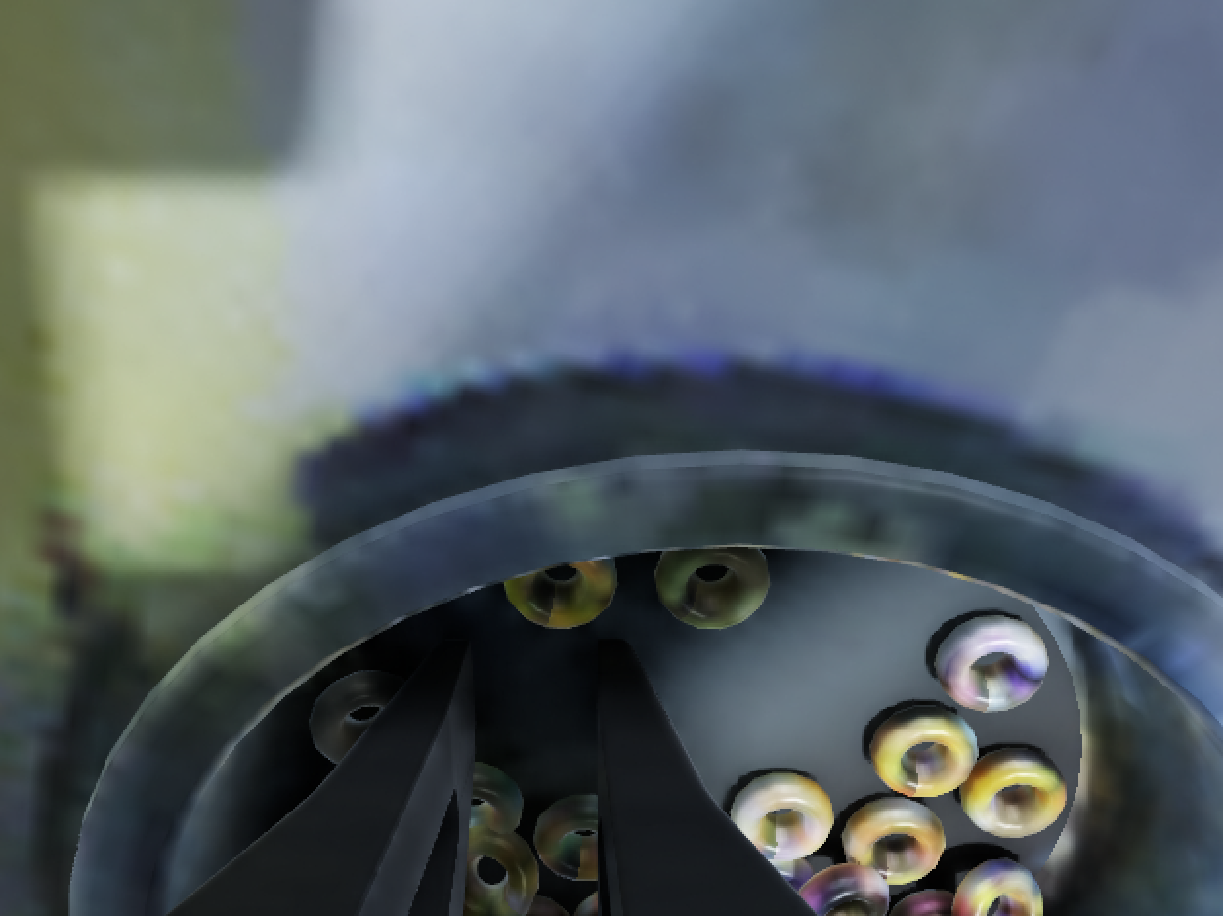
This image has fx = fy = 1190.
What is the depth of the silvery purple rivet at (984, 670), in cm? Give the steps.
True span ≈ 1.1 cm
Endpoints: (954, 701), (1029, 626)
Apparent span = √((1029 - 954)² + (701 - 626)²) = 106 px
Distance = focal length · true span / apparent span = 1190 · 1.1 / 106 = 12.3 cm
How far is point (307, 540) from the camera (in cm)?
9.2
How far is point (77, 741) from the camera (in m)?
0.101
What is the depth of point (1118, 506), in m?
0.090
